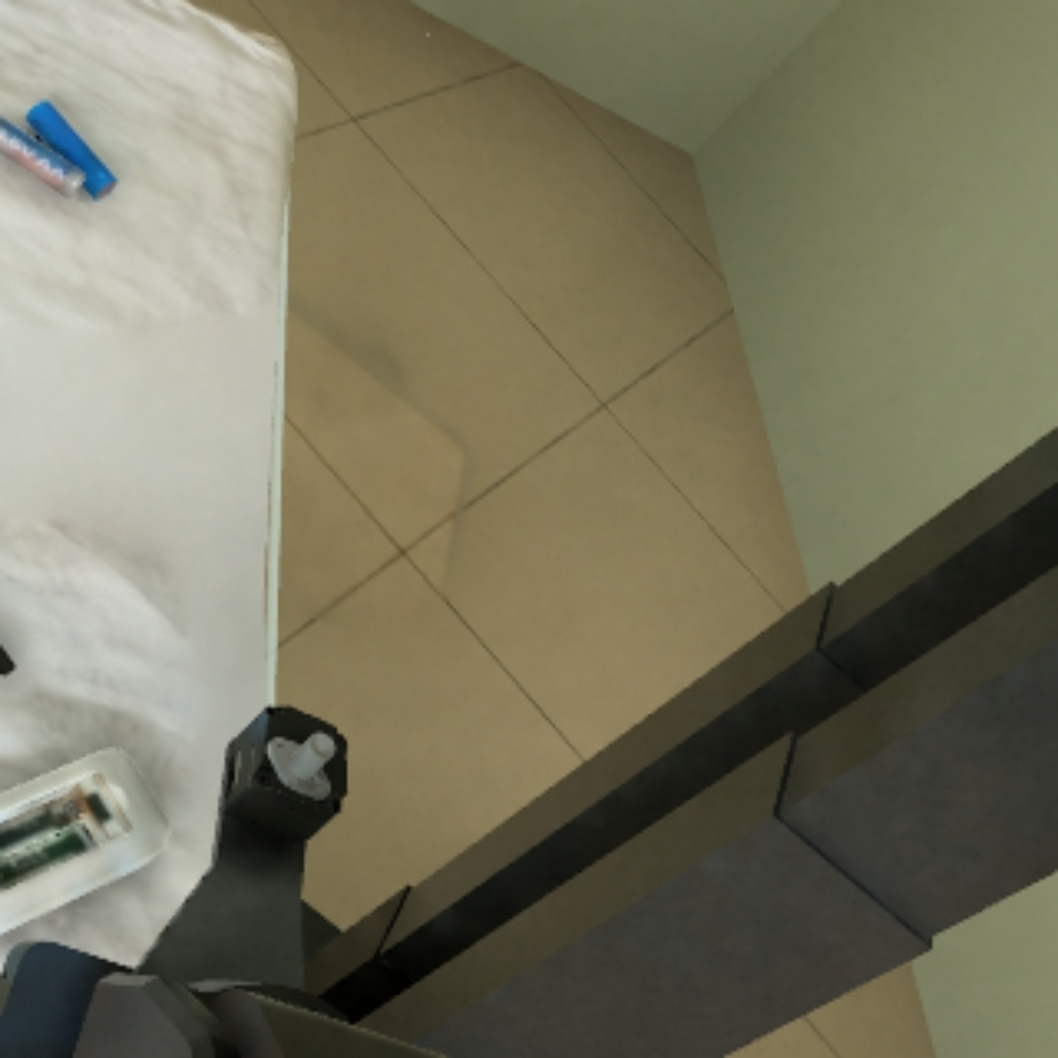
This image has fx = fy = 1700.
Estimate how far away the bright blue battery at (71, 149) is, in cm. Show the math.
True size: about 5.2 cm
Opposite edges: (33, 106), (110, 194)
Apparent size = sqrt((110 - 33)^2 + (194 - 106)^2) = 117 px
Distance = focal length * true size / apparent size = 1700 * 5.2 / 117 = 75.6 cm
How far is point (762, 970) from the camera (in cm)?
61.8
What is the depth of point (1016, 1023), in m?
1.934
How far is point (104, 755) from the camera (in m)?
0.578
